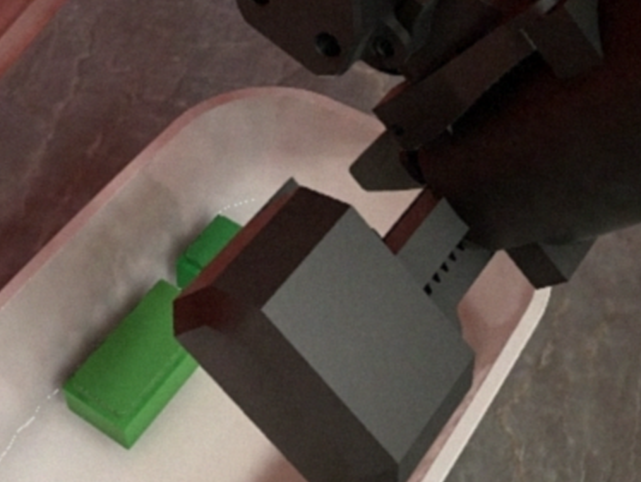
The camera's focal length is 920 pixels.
Depth check: is the spot at pixel (225, 52) in front of the green long toy brick @ (151, 369) from the camera's point of view? no
whats closer to the camera the spot at pixel (278, 469) or the spot at pixel (542, 194)
Reply in plain English. The spot at pixel (542, 194), I think.
Range to the spot at pixel (422, 415)? [cm] No need to be exact. Reply in plain English. Maybe 20 cm.
Find the depth of the spot at pixel (412, 376). [cm] No need to be exact. Reply in plain English. Somewhere near 20 cm.
